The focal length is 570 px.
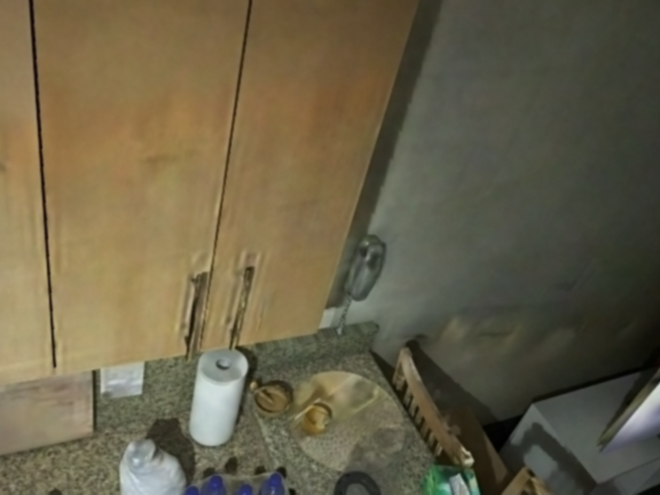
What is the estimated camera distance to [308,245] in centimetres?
114.9

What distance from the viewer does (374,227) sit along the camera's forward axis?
1694 millimetres

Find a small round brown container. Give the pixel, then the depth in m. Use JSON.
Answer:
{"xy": [268, 411], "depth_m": 1.698}

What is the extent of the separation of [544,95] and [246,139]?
107.3 cm

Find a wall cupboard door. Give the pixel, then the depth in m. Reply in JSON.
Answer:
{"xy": [314, 67], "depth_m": 0.905}

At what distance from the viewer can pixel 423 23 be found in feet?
4.370

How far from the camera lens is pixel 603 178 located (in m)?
2.030

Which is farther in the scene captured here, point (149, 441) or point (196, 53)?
point (149, 441)

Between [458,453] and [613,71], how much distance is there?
1220mm

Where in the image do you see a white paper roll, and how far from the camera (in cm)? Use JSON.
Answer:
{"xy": [211, 392], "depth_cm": 156.2}

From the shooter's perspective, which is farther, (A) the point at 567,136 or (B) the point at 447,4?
(A) the point at 567,136

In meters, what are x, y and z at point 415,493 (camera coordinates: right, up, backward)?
(0.239, -0.688, -1.596)

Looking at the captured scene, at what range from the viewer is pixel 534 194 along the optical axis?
1.920 metres

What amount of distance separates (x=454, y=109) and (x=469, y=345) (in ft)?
3.867

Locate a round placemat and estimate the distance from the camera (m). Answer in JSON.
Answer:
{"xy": [350, 421], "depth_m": 1.740}

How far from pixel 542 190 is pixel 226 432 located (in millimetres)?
1286

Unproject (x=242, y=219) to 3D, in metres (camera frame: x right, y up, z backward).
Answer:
(-0.158, 0.051, -1.037)

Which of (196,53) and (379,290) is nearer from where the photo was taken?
(196,53)

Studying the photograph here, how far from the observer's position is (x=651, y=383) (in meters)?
2.255

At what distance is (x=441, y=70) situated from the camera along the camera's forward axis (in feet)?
4.718

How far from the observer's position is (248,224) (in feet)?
3.442
